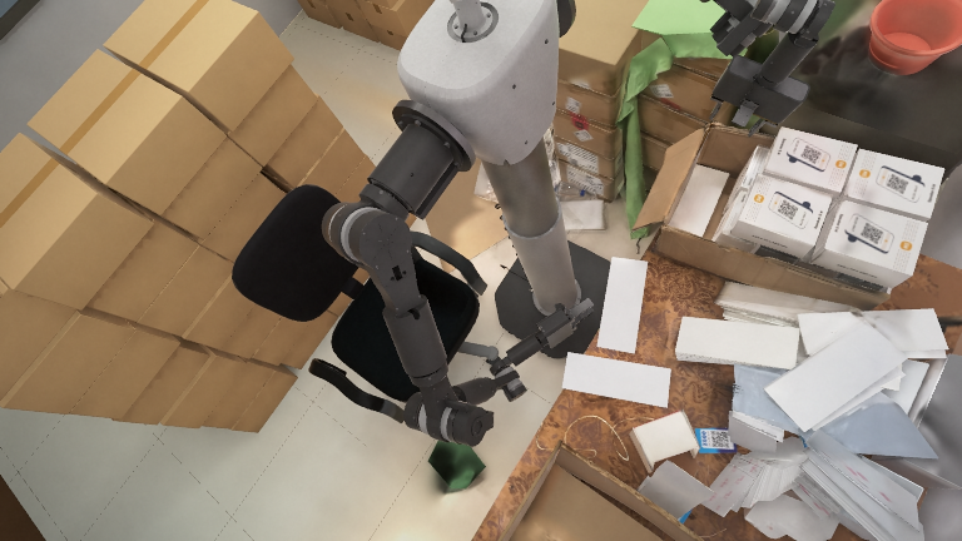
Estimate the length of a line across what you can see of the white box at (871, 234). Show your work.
True size ≈ 14.5 cm
Opposite edges: (858, 277), (879, 209)
Size in the image = √((879 - 858)² + (277 - 209)²) = 71 px
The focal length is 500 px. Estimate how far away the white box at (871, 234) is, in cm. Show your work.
Distance = focal length · true size / size in the image = 500 · 14.5 / 71 = 102.1 cm
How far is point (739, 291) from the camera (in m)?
1.232
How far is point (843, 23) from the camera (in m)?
1.648
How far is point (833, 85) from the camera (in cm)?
157.3
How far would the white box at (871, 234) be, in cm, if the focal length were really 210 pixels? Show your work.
Distance = focal length · true size / size in the image = 210 · 14.5 / 71 = 42.9 cm
